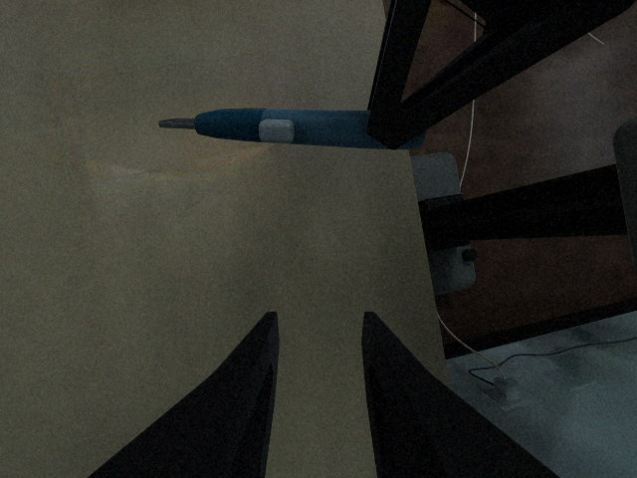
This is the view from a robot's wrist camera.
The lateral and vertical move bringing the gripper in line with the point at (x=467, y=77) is 50 millimetres to the right and 68 millimetres up.
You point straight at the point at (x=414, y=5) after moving 29 millimetres to the right and 88 millimetres up.
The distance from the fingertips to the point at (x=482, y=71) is 100 millimetres.
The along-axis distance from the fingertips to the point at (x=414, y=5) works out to 48 millimetres.
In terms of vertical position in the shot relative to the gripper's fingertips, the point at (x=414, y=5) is further up.
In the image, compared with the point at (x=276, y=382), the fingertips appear higher.
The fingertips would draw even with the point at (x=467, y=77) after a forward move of 48 millimetres.
